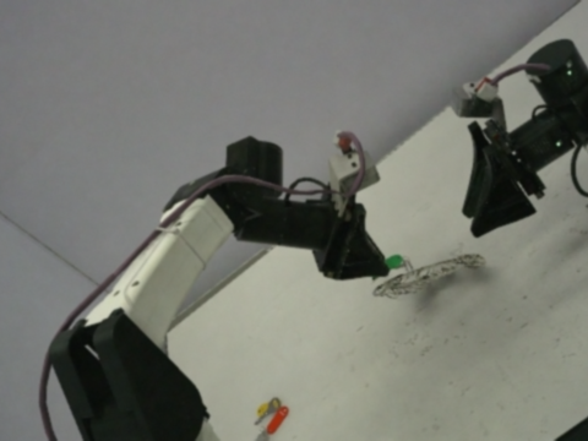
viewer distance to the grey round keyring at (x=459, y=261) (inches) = 34.6
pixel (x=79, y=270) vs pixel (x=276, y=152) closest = pixel (x=276, y=152)
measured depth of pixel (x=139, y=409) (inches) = 21.2
